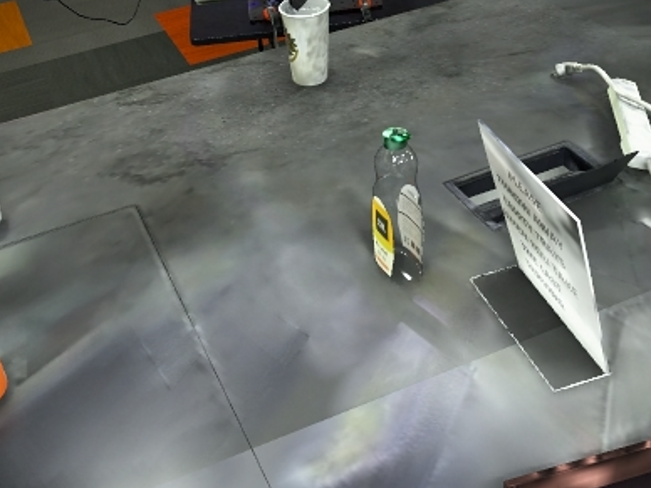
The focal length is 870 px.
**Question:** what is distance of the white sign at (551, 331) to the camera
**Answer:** About 1.10 m

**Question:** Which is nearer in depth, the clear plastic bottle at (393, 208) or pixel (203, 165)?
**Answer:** The clear plastic bottle at (393, 208)

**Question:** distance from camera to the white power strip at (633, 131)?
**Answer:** About 1.35 m

